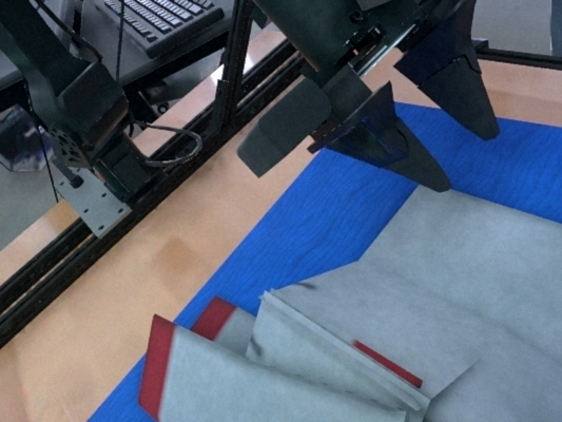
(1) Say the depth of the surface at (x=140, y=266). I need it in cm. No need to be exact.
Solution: 49 cm
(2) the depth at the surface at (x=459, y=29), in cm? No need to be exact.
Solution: 23 cm
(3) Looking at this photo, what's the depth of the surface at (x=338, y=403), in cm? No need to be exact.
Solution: 18 cm
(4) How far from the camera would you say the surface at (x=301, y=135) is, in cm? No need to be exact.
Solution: 19 cm
